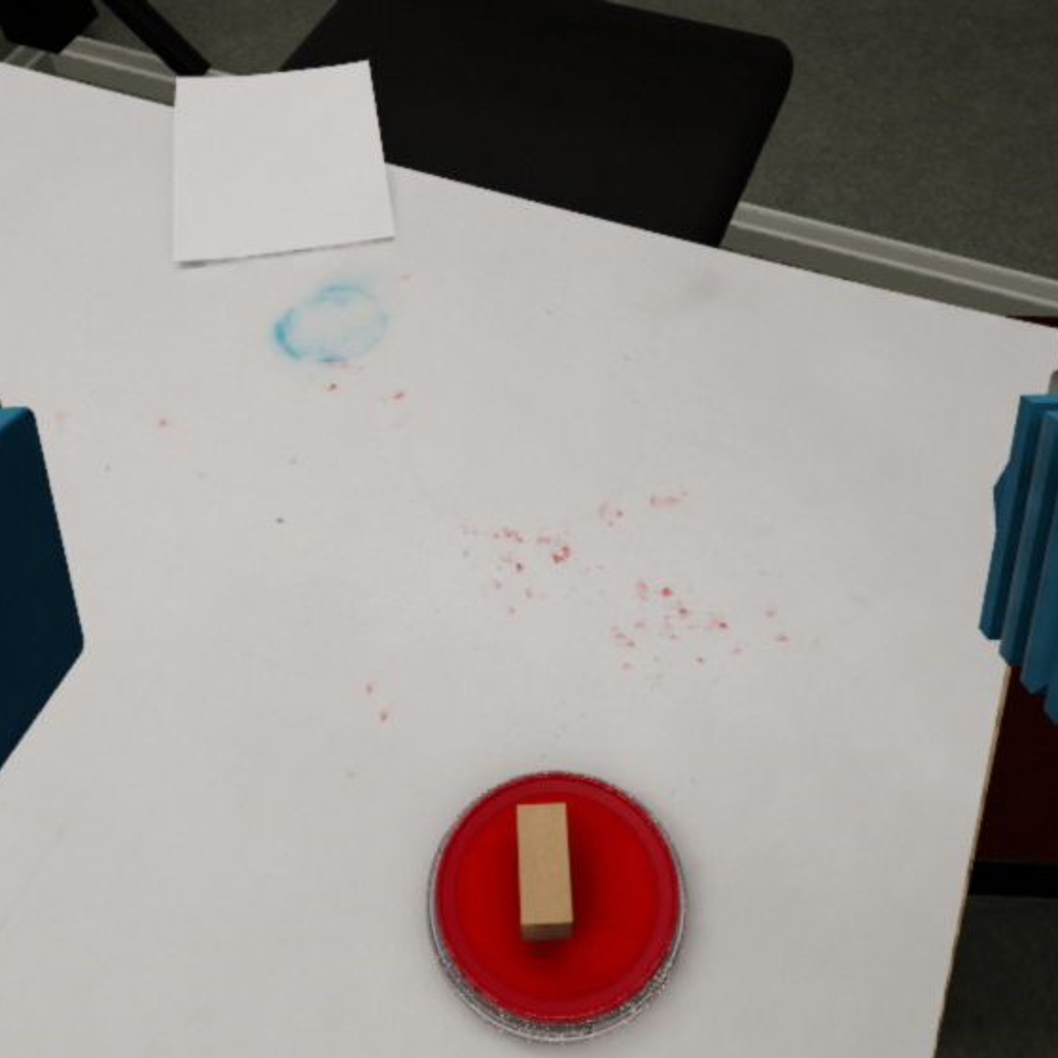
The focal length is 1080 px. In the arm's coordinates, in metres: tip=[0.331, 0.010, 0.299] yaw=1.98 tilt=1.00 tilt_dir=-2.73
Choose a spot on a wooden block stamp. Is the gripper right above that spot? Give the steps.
Wooden block stamp: pixel (540, 907)
Going straight down, the gripper lands at: (539, 1034)
Offset right in the picture ≈ 0.002 m
Offset up in the picture ≈ 0.029 m
Picture right, in the arm's axes = (cos(yaw), sin(yaw)) = (cos(1.98), sin(1.98)) = (-0.398, 0.917)
Picture up, in the arm's axes = (-sin(yaw), cos(yaw)) = (-0.917, -0.398)
Move = offset right × picture right + offset up × picture up = 0.002 × (-0.398, 0.917) + 0.029 × (-0.917, -0.398) = (-0.027, -0.010) m
New position = tip + move = (0.331, 0.010) + (-0.027, -0.010) = (0.304, 0.000) m
Length of the move = √((-0.027)² + (-0.010)²) = 0.029 m
Lined up (within 0.02 m)? 0.029 ≥ 0.02, so no
